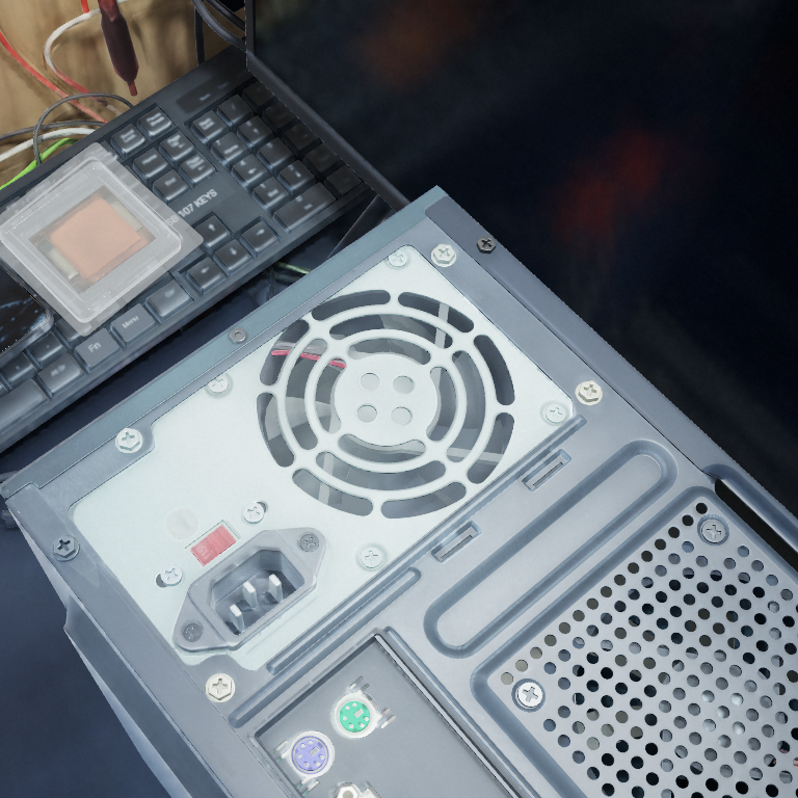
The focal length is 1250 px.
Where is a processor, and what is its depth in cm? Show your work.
Position in the image: (68, 223)
Edge pixels: (30, 285), (148, 189)
Size in pixels = √((148 - 30)² + (285 - 189)²) = 152 px
Physical size ≈ 8.5 cm
Distance = focal length · physical size / size in pixels = 1250 · 8.5 / 152 = 69.9 cm
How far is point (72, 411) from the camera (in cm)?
68.4
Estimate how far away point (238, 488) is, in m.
0.360
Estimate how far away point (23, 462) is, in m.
0.670
